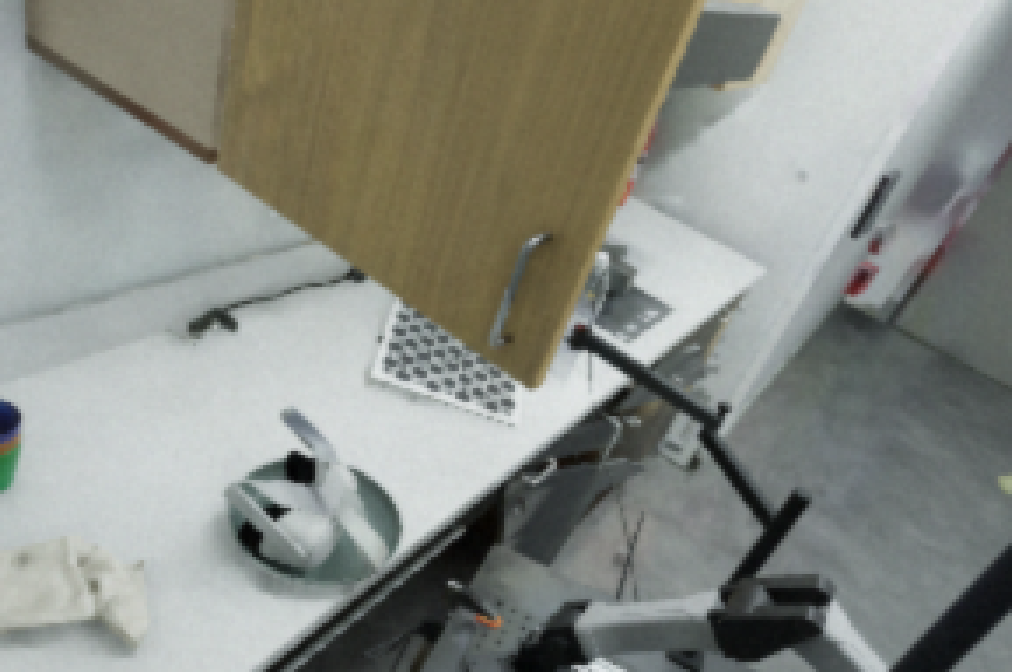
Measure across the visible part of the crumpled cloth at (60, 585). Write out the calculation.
True size ≈ 10.9 cm
Edges: (59, 622), (63, 535)
Size in pixels = √((63 - 59)² + (622 - 535)²) = 87 px
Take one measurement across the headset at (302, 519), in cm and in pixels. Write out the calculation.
True size ≈ 17.1 cm
Edges: (266, 556), (350, 472)
Size in pixels = √((350 - 266)² + (556 - 472)²) = 119 px
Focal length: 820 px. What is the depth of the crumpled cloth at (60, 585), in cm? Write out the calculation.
Depth = focal length × true size / size in pixels = 820 × 10.9 / 87 = 102.7 cm
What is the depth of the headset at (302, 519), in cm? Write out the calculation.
Depth = focal length × true size / size in pixels = 820 × 17.1 / 119 = 117.8 cm
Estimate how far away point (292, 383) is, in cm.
146.4
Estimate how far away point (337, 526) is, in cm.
112.7
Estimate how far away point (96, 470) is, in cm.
117.0
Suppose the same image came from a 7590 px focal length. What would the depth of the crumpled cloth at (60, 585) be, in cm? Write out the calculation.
Depth = focal length × true size / size in pixels = 7590 × 10.9 / 87 = 950.9 cm
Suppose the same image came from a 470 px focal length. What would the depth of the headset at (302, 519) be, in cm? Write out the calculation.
Depth = focal length × true size / size in pixels = 470 × 17.1 / 119 = 67.5 cm
